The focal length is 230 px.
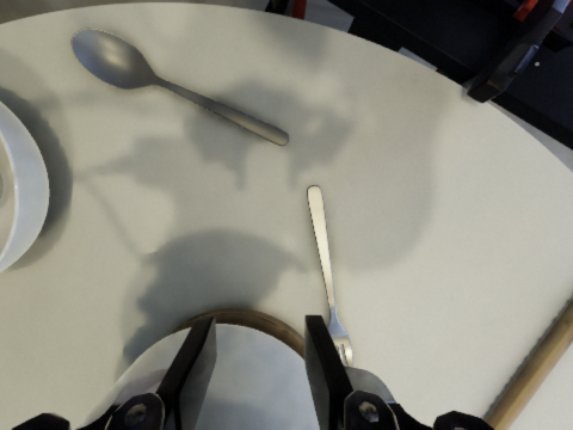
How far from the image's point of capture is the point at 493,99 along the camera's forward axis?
0.774ft

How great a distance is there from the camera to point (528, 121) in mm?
240

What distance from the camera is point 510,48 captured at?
180 mm

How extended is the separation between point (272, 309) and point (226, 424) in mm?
116

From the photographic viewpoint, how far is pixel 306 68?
0.20 meters

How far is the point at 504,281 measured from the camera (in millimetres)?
230

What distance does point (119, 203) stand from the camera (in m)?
0.20

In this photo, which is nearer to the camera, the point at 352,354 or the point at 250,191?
the point at 250,191

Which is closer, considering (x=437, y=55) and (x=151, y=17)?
(x=151, y=17)

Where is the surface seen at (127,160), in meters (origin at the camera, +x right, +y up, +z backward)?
(-0.150, 0.051, -0.201)

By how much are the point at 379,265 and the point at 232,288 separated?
0.14 meters

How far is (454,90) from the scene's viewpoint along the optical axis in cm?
20.6

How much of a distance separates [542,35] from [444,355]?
27.3 cm

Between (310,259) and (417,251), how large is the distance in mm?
98

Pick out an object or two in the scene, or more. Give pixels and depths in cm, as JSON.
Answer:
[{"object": "silver fork", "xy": [343, 337], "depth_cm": 22.9}, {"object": "silver spoon", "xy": [116, 60], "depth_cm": 18.5}]

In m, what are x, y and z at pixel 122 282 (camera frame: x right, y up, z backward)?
(-0.166, -0.067, -0.215)

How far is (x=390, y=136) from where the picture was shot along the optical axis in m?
0.21
